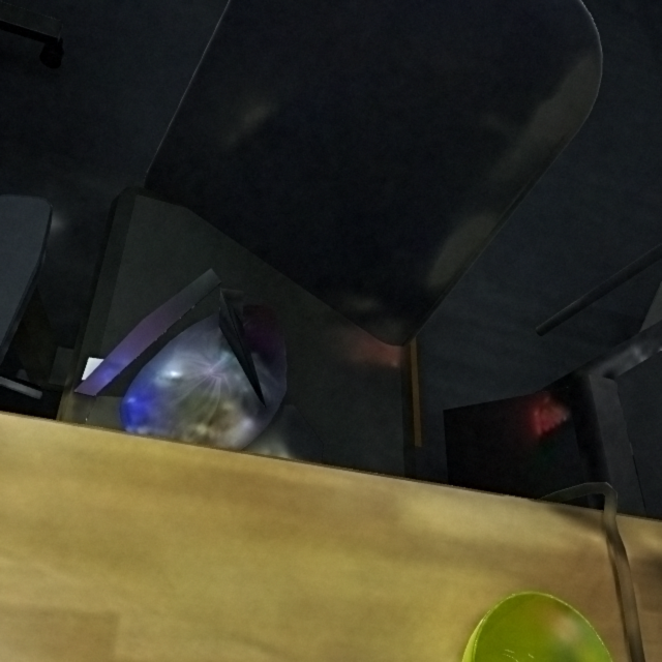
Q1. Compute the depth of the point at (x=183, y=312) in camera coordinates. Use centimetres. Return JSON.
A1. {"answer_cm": 71.2}

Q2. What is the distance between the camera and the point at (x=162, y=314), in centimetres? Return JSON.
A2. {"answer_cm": 70.9}

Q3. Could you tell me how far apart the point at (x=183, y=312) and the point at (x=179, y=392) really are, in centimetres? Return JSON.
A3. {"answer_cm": 8.4}

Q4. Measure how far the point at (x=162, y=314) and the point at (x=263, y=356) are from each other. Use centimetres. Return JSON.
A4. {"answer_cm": 11.8}

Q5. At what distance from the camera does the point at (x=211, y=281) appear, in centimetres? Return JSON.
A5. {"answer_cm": 72.3}

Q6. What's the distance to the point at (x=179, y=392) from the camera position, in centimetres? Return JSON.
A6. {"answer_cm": 69.1}

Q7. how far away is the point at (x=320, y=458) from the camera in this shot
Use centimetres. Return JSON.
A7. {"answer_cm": 75.7}

